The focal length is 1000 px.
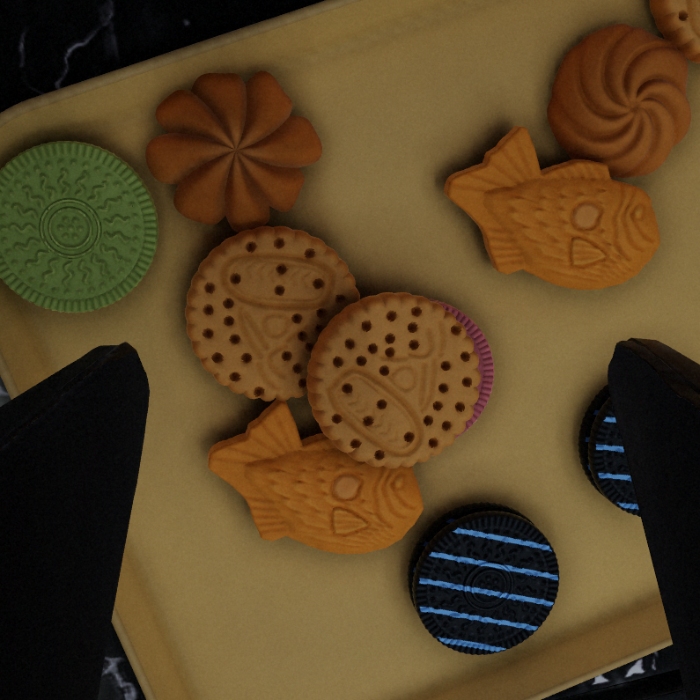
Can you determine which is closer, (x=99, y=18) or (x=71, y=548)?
(x=71, y=548)

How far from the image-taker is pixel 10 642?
107 mm

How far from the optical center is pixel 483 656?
1.063 feet

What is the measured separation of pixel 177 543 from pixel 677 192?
0.185 meters

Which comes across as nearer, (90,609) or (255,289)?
(90,609)

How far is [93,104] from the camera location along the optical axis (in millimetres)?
263

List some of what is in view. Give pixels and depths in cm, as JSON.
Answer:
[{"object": "orange fish-shaped cookie", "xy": [531, 222], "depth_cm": 28.2}, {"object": "green round cookie", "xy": [90, 242], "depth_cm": 26.9}, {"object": "swirl cookie", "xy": [607, 86], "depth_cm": 27.7}, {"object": "black round cookie", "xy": [459, 571], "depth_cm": 30.3}]

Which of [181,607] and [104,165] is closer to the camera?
[104,165]

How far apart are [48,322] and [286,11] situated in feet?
0.357

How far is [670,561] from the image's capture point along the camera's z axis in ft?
0.428

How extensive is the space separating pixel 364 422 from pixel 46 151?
111mm

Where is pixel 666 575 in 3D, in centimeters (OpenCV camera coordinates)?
(4.3, 3.0, 13.4)

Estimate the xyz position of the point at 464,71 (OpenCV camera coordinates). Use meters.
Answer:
(0.033, -0.080, 0.286)

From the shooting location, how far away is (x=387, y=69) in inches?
11.10

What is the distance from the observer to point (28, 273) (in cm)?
26.8

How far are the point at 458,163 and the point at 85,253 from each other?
108 mm

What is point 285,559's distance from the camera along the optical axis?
0.306m

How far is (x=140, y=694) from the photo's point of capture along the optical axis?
310mm
